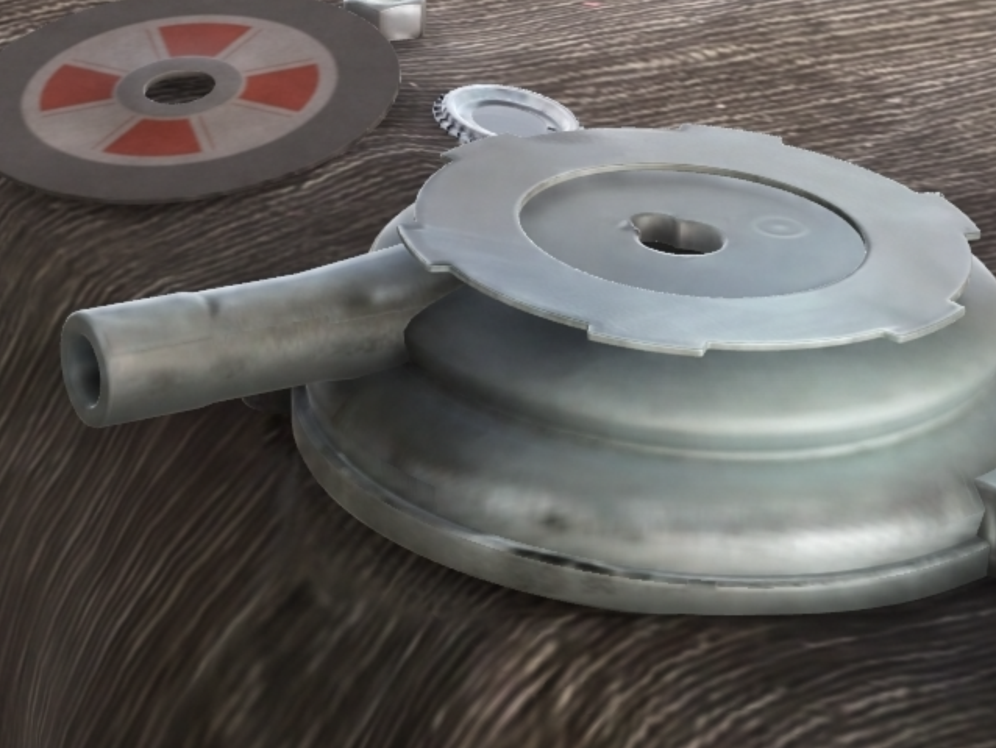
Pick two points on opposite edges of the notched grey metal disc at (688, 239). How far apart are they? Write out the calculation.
Actual span ≈ 9.9 cm
Opposite edges: (415, 205), (970, 275)
Apparent span = √((970 - 415)² + (275 - 205)²) = 559 px
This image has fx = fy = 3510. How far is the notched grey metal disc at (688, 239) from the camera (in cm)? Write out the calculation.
Distance from the camera = focal length × actual span / apparent span = 3510 × 9.9 / 559 = 62.2 cm
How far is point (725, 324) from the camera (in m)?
0.594
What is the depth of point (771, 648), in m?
0.570
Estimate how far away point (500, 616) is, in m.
0.594
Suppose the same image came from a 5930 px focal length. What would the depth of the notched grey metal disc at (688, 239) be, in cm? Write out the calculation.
Distance from the camera = focal length × actual span / apparent span = 5930 × 9.9 / 559 = 105.0 cm
